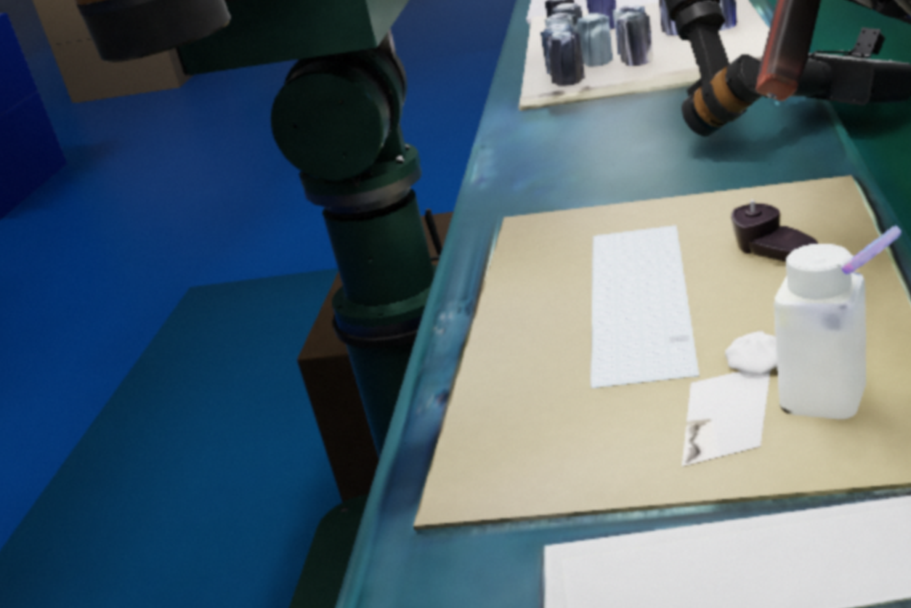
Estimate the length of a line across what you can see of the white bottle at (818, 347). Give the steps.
True size ≈ 12.4 cm
Edges: (803, 415), (842, 247)
Size in pixels = √((842 - 803)² + (415 - 247)²) = 172 px
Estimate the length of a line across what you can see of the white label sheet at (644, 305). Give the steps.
True size ≈ 8.6 cm
Edges: (592, 312), (687, 300)
Size in pixels = √((687 - 592)² + (312 - 300)²) = 96 px
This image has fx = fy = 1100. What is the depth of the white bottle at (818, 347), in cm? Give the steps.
Distance = focal length · true size / size in pixels = 1100 · 12.4 / 172 = 79.3 cm
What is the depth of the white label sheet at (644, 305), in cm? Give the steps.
Distance = focal length · true size / size in pixels = 1100 · 8.6 / 96 = 98.5 cm
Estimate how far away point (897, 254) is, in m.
1.007
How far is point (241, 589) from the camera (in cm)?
193.8
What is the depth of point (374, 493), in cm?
80.6
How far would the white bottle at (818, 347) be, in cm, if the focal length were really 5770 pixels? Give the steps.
Distance = focal length · true size / size in pixels = 5770 · 12.4 / 172 = 416.0 cm
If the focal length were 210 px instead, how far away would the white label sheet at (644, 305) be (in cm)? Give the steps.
Distance = focal length · true size / size in pixels = 210 · 8.6 / 96 = 18.8 cm
